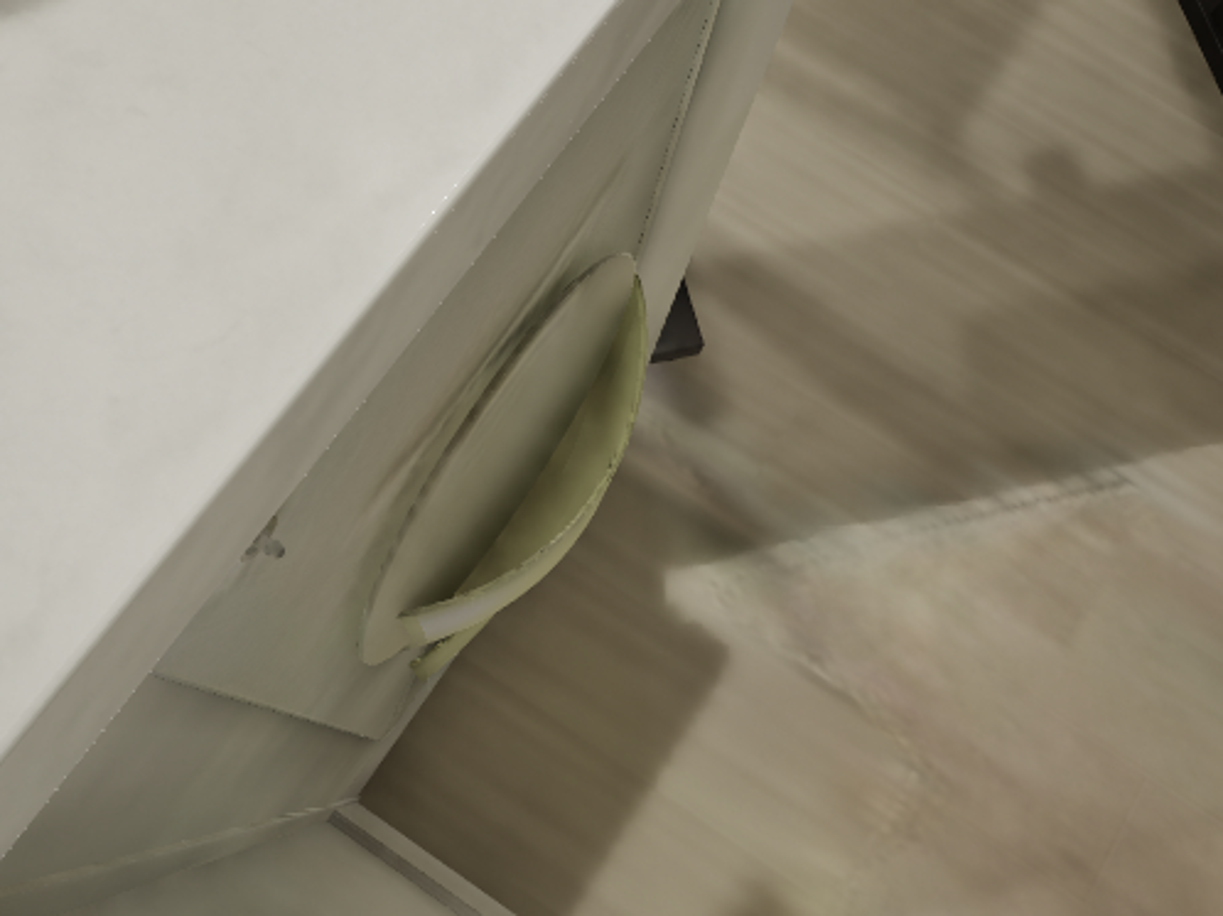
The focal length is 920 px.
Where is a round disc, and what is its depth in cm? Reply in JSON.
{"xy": [430, 543], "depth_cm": 48.5}
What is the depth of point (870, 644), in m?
1.18
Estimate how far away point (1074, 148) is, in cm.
136.5
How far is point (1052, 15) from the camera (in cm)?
141.6
